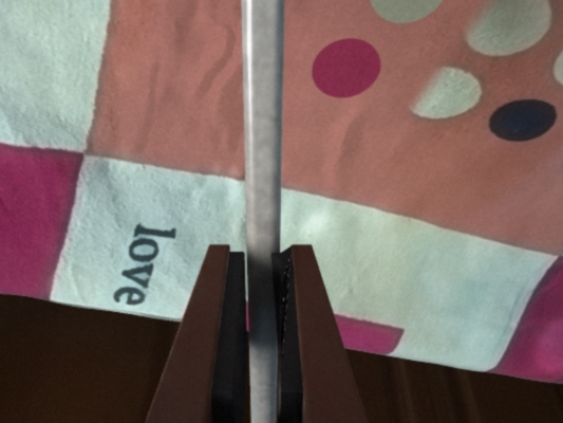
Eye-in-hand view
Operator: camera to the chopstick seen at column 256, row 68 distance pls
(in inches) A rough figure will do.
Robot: 3
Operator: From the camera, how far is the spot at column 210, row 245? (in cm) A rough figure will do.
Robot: 9
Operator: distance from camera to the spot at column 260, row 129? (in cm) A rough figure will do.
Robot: 8
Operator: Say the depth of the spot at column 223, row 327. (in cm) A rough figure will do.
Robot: 7
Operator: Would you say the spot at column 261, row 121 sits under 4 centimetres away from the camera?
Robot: no
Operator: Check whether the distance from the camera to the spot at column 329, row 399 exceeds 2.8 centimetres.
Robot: yes
